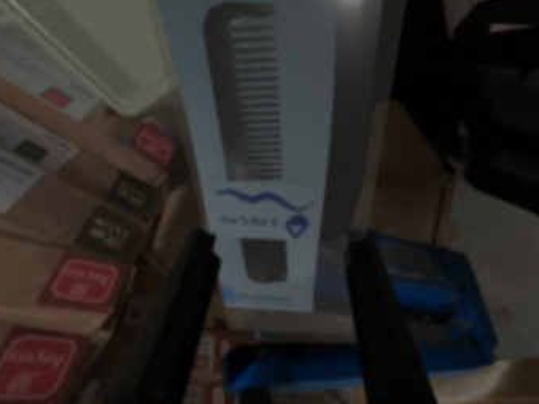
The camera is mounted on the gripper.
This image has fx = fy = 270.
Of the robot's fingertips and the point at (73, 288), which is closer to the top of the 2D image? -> the robot's fingertips
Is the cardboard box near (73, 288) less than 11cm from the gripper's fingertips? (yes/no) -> no
